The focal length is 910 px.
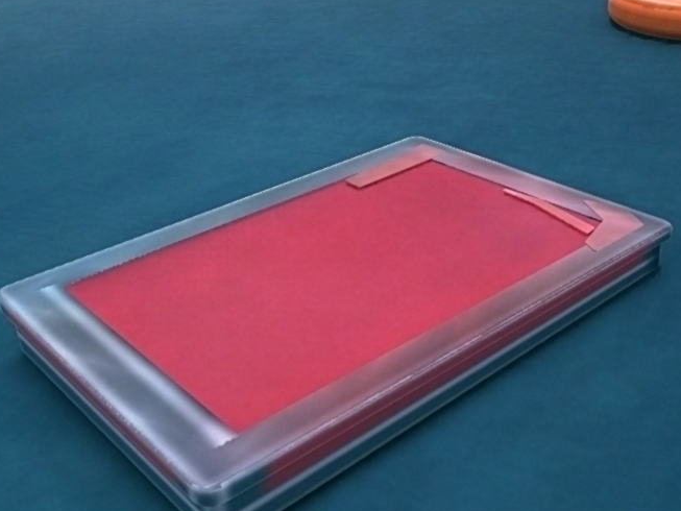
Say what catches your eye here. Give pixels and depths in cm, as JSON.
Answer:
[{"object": "orange disc", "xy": [664, 1], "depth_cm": 37.3}]

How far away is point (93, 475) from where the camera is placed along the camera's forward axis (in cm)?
16.7

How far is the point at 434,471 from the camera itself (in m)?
0.162

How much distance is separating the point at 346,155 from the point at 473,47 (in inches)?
4.87

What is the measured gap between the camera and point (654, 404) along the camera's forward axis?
0.174 metres

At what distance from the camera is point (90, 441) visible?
0.577ft

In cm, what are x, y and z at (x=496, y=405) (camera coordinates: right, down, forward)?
(3.0, 2.9, 17.7)

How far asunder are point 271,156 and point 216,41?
0.154 metres

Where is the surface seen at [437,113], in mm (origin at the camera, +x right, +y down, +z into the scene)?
(34, -50, 319)

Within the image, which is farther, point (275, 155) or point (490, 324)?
point (275, 155)

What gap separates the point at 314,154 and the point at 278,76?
0.089m

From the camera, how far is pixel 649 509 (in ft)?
0.496

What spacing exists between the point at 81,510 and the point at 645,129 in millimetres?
212

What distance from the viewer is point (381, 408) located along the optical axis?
161mm

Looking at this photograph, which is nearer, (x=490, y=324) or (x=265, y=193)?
(x=490, y=324)

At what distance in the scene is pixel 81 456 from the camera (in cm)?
17.2

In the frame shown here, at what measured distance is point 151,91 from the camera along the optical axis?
14.43 inches

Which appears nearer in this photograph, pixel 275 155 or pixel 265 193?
pixel 265 193
